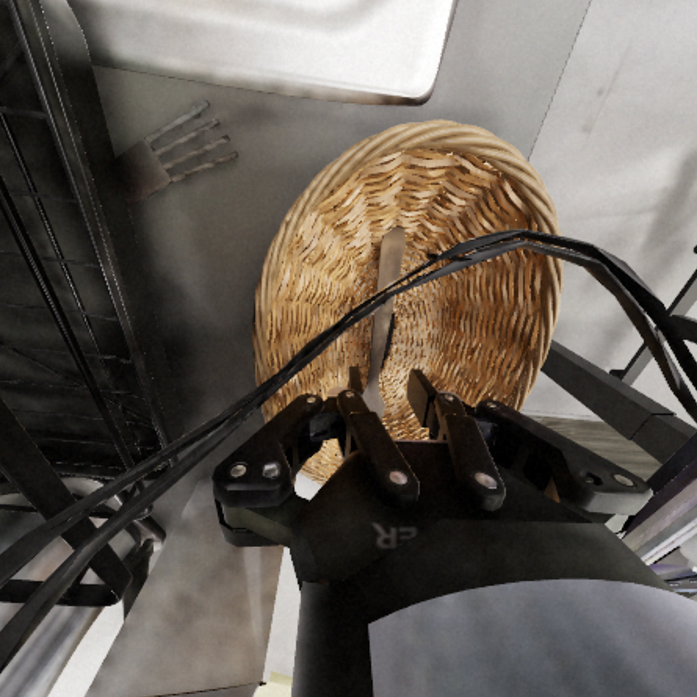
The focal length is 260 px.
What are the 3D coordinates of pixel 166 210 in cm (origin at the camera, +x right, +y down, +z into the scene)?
(-11.0, -8.0, 15.8)

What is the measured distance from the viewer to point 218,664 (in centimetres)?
11.4

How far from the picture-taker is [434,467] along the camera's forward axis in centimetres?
8.4

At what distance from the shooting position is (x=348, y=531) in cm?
6.0

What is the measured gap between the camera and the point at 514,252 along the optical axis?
0.130m

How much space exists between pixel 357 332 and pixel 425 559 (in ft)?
0.521

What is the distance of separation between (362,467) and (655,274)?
5.177 ft

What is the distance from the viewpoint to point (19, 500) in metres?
0.234

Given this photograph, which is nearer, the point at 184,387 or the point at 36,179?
the point at 36,179

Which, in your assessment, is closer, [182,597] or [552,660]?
[552,660]

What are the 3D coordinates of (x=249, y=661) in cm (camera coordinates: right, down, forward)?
(-4.7, 15.0, 10.8)

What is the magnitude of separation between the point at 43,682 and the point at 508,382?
44.2 centimetres

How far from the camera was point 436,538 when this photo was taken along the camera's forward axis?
3.9 cm

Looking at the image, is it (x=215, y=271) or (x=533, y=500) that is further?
(x=215, y=271)

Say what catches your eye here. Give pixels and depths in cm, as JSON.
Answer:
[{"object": "fork", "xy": [143, 171], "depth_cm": 14.6}, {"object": "black dish rack", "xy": [38, 484], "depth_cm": 8.5}]

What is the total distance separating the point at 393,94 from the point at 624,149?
1229mm

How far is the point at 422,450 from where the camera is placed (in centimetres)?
9.2

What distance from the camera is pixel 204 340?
196mm
